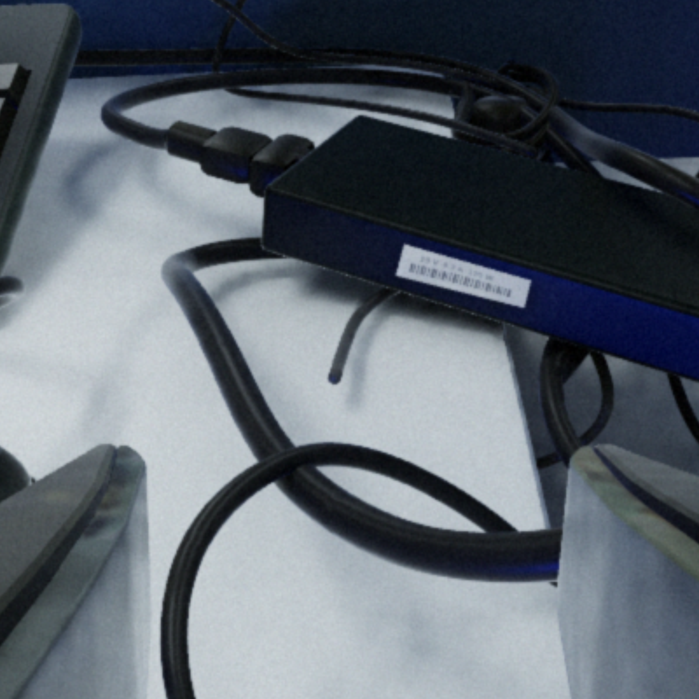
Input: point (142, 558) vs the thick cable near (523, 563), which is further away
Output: The thick cable near (523, 563).
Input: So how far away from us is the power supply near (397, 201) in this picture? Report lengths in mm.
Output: 370 millimeters.
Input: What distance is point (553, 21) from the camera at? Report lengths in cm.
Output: 61.6 centimeters.
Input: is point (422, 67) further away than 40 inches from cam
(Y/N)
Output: N.
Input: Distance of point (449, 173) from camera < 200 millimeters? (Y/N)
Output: N.
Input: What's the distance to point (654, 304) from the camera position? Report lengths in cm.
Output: 33.9 centimeters.
